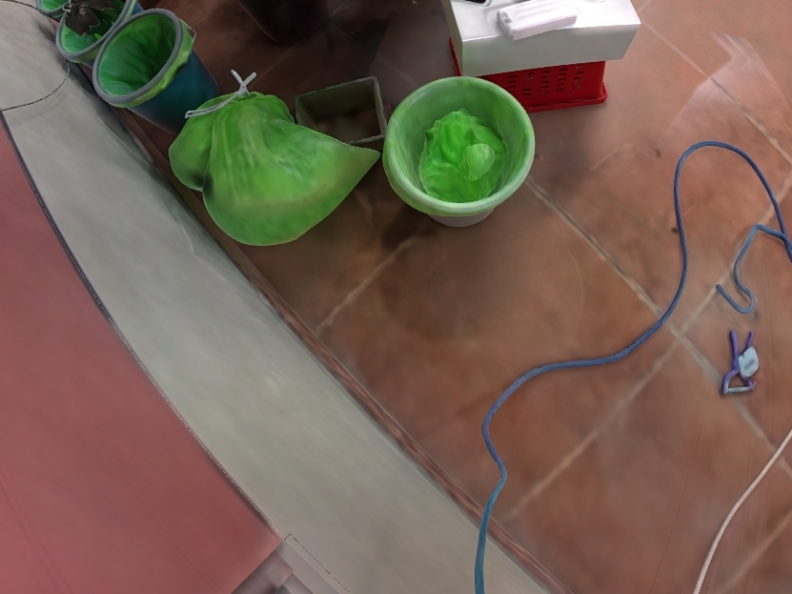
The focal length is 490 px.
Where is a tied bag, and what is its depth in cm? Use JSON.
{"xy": [289, 196], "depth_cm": 90.5}
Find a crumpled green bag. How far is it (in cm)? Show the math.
Position in the image: (460, 148)
Edge pixels: (424, 142), (499, 175)
Span in the image = sqrt((499 - 424)**2 + (175 - 142)**2) = 82 px
Real span ~ 16.1 cm
Distance = focal length * real span / span in the image = 490 * 16.1 / 82 = 96.2 cm
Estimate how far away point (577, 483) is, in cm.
97.6
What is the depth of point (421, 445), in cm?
104.5
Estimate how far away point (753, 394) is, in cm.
92.9
